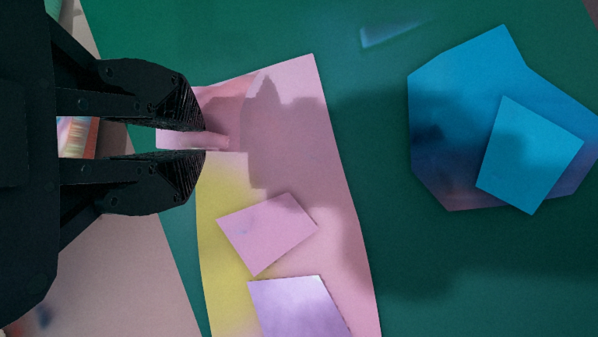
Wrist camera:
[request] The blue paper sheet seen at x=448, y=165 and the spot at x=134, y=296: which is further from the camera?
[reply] the spot at x=134, y=296
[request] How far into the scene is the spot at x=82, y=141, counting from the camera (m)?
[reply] roughly 0.246 meters
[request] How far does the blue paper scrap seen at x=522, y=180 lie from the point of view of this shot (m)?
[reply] roughly 0.223 meters
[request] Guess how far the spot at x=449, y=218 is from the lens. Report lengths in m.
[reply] roughly 0.235 meters
